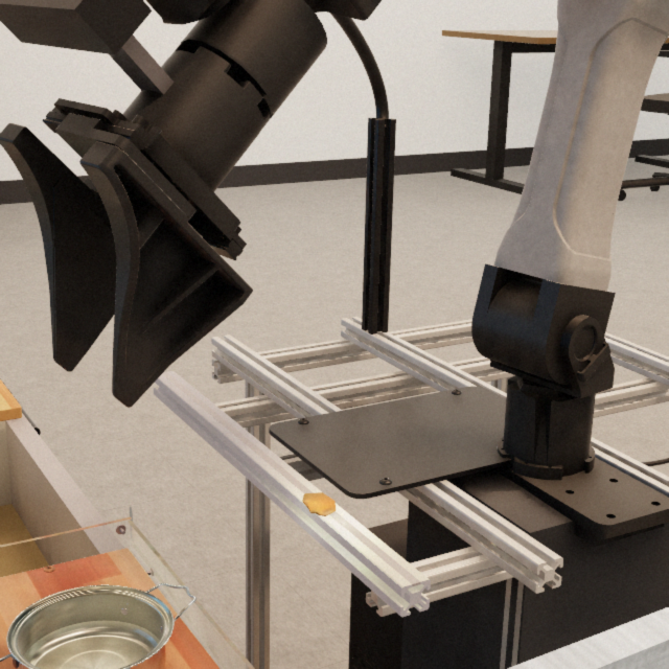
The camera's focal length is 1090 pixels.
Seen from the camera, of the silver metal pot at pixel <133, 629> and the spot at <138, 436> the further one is the spot at <138, 436>.
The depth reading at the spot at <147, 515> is 6.5 ft.
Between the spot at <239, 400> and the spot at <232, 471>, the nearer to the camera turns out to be the spot at <239, 400>.
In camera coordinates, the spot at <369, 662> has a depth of 3.4 ft.
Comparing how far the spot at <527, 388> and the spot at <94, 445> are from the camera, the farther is the spot at <94, 445>.
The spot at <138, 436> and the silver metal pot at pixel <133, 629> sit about 5.4 ft from each other.
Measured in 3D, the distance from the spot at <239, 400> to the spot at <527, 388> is 0.9 ft.
